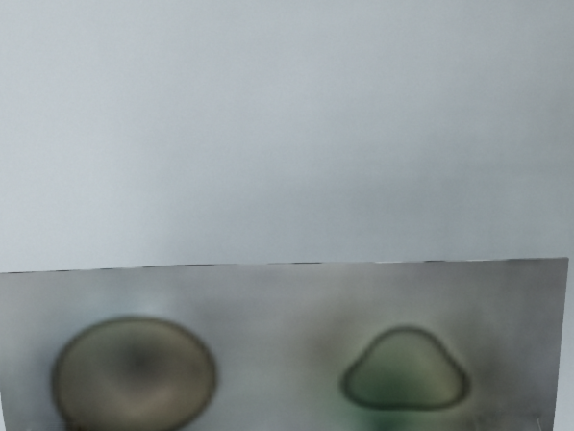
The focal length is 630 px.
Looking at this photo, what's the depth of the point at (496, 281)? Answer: 7.8 cm
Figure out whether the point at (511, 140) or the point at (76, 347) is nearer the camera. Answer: the point at (76, 347)
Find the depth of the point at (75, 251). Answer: 14.3 cm
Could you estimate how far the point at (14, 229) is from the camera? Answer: 14.1 cm
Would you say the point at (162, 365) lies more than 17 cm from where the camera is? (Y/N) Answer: N
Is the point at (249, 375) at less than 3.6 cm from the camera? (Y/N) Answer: N
